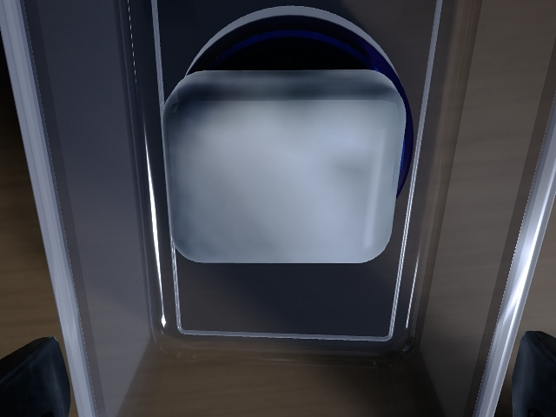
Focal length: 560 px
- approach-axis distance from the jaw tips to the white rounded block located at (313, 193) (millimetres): 62
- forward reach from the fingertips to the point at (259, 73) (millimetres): 80
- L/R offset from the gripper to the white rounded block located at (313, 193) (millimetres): right: 8
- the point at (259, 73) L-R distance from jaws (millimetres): left: 6
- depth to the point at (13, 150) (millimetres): 203
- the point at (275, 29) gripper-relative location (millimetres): left: 2, up: 39, forward: 94
